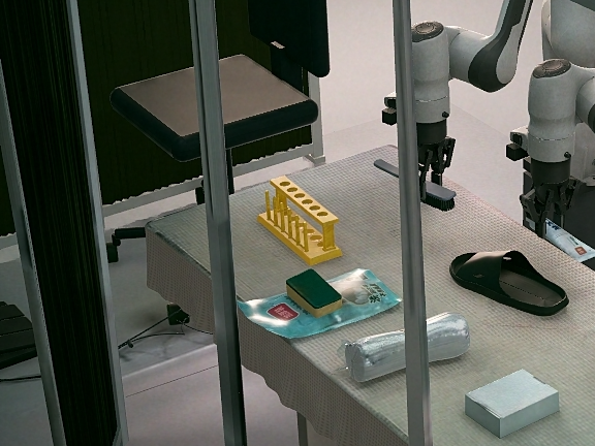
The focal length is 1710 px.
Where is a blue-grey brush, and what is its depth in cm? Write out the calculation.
Location: (443, 194)
Endpoints: (426, 192), (454, 203)
Span in the image = √((454 - 426)² + (203 - 192)²) = 30 px
Real span ≈ 5.8 cm
Depth = focal length · real span / span in the image = 1710 · 5.8 / 30 = 330.6 cm
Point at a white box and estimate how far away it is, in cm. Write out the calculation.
Location: (537, 401)
Endpoints: (474, 420), (550, 386)
Span in the image = √((550 - 474)² + (420 - 386)²) = 83 px
Real span ≈ 14.4 cm
Depth = focal length · real span / span in the image = 1710 · 14.4 / 83 = 296.7 cm
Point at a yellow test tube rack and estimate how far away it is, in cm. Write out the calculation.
Location: (279, 220)
Endpoints: (284, 243), (318, 203)
Span in the image = √((318 - 284)² + (243 - 203)²) = 52 px
Real span ≈ 11.2 cm
Depth = focal length · real span / span in the image = 1710 · 11.2 / 52 = 368.3 cm
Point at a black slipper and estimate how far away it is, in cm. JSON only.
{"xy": [468, 272], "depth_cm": 330.9}
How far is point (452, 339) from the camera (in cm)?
305.6
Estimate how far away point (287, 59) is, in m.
4.723
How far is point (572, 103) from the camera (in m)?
3.118
